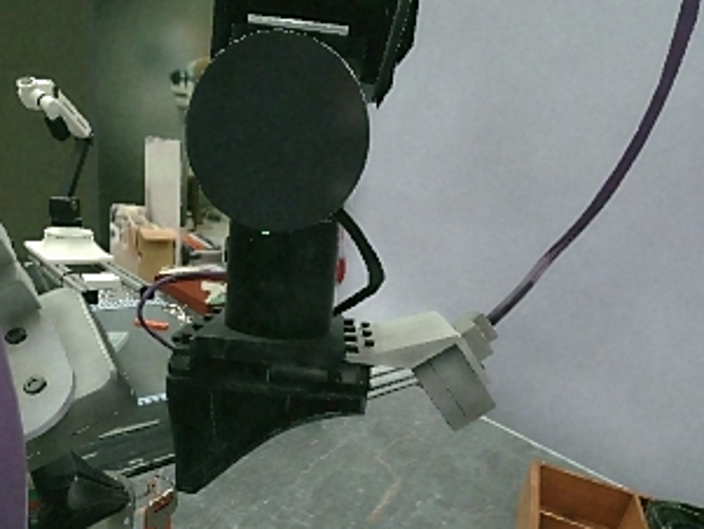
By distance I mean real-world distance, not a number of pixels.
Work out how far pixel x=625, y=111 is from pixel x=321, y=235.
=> 54.7 cm
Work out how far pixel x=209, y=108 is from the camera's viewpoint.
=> 15.1 cm
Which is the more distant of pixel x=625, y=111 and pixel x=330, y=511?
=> pixel x=625, y=111
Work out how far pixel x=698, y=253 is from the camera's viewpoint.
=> 59.0 cm
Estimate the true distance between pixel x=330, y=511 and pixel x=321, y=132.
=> 37.7 cm
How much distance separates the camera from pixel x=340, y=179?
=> 15.6 cm
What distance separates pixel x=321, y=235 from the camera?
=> 22.8 cm
